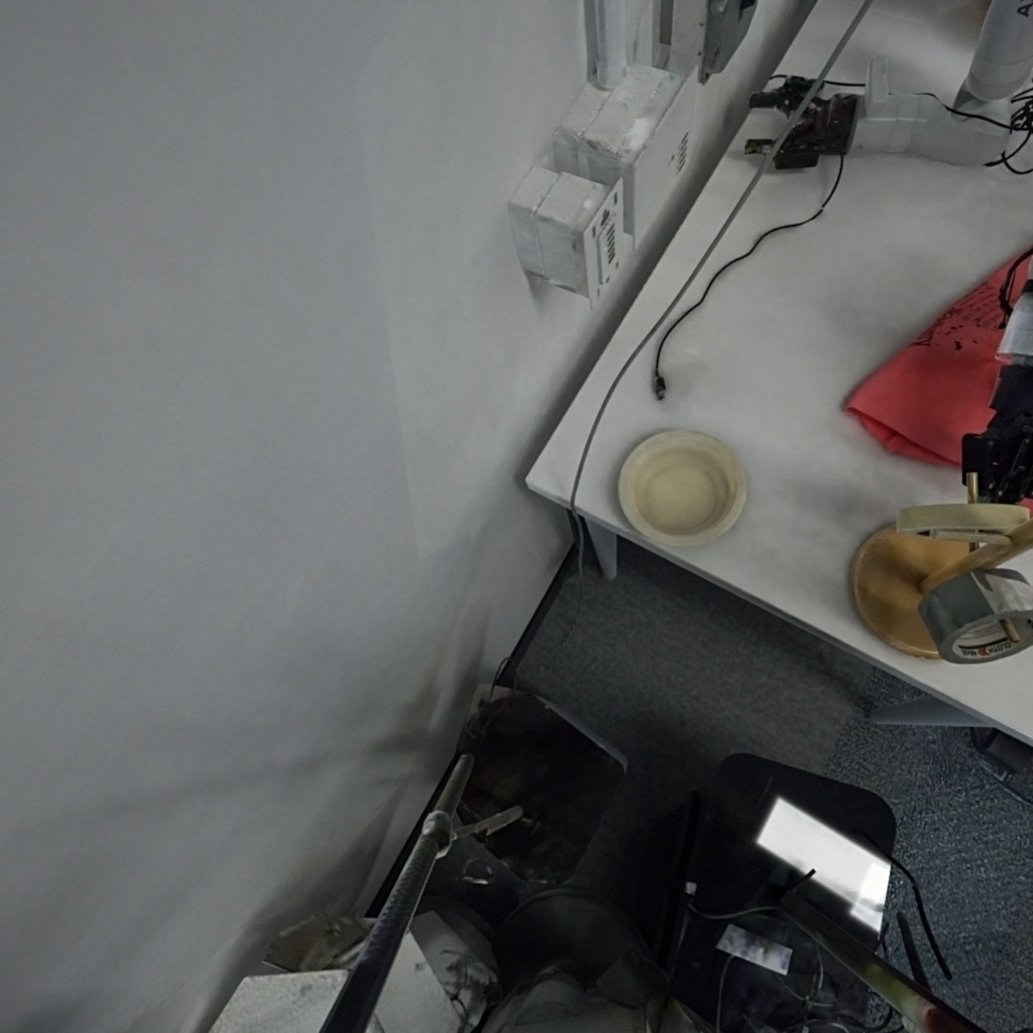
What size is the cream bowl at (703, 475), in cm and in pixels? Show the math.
True size ≈ 15.9 cm
Edge pixels: (618, 488), (747, 488)
Size in the image = 747 − 618 = 129 px
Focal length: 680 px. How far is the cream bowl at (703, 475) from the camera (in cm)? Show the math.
Distance = focal length × true size / size in the image = 680 × 15.9 / 129 = 83.8 cm
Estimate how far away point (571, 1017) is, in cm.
108.0
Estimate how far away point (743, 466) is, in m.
0.895
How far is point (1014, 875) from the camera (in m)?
1.313
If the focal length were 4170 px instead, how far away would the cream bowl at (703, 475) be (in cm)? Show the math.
Distance = focal length × true size / size in the image = 4170 × 15.9 / 129 = 514.0 cm
